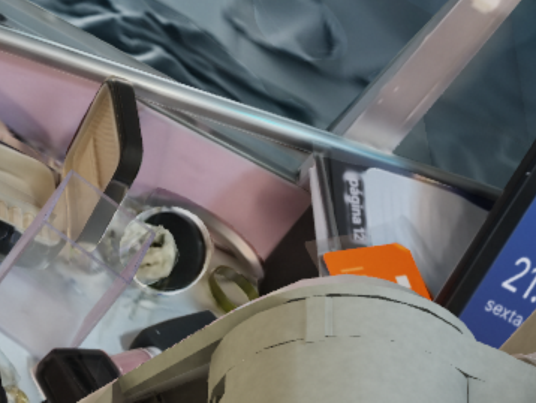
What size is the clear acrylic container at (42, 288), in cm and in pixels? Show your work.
Real size ≈ 12.5 cm
Opposite edges: (14, 341), (117, 203)
Apparent size = √((117 - 14)² + (341 - 203)²) = 172 px
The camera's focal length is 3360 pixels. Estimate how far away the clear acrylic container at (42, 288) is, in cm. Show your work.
Distance from the camera = focal length · real size / apparent size = 3360 · 12.5 / 172 = 244.2 cm
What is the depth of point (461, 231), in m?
2.569
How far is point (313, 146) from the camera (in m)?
2.551
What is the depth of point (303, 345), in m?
1.430
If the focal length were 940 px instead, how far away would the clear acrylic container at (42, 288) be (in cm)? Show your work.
Distance from the camera = focal length · real size / apparent size = 940 · 12.5 / 172 = 68.3 cm
